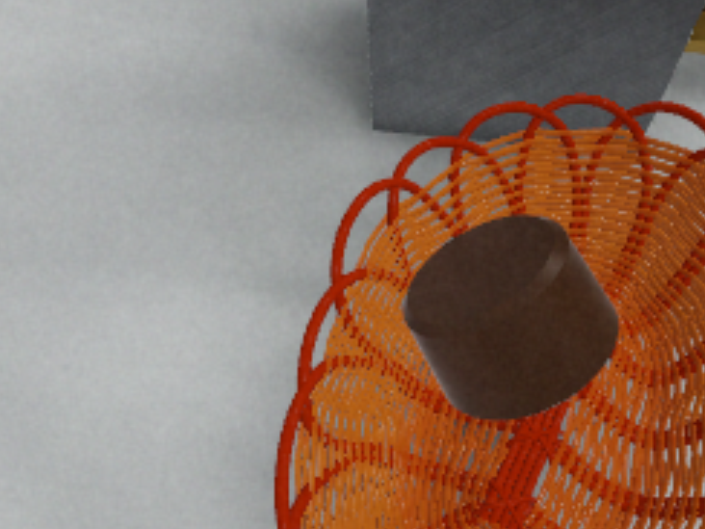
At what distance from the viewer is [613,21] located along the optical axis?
203 millimetres

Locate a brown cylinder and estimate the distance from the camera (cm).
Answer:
(509, 290), 14.0 cm

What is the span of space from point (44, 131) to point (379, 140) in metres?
0.151

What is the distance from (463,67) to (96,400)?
178 mm

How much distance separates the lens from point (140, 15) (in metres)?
0.328

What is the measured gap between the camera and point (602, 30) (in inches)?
8.11

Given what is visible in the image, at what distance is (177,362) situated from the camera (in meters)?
0.202

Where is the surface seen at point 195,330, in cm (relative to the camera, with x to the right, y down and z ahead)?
(-5.5, 2.5, 20.9)

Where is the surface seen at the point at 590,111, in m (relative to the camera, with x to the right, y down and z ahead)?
(0.095, -0.059, 0.232)

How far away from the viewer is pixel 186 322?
0.693 feet

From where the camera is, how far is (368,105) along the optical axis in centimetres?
27.5

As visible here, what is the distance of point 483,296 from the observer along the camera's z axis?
14.4 centimetres

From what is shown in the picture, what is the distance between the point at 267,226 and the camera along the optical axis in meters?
0.235
